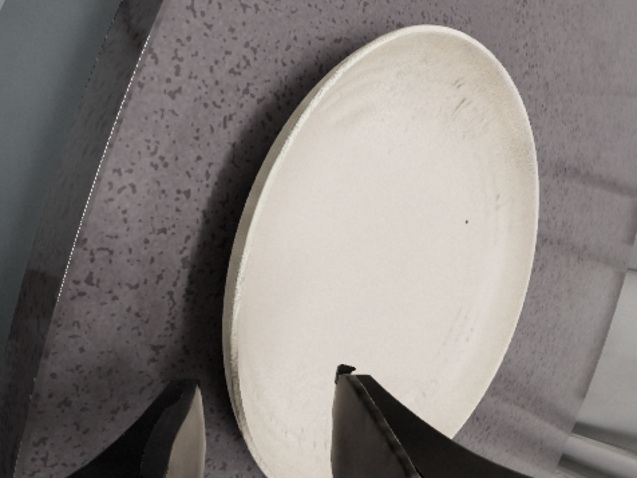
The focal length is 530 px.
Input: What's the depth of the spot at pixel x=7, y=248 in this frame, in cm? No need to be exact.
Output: ~25 cm.
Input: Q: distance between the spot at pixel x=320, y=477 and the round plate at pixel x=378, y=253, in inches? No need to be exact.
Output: ~4 in.
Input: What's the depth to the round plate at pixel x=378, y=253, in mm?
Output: ~220 mm.
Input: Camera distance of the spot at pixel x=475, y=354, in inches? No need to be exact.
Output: ~11 in.
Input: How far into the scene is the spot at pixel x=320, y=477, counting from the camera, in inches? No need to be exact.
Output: ~8 in.
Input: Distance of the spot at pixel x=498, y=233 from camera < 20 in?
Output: Yes.
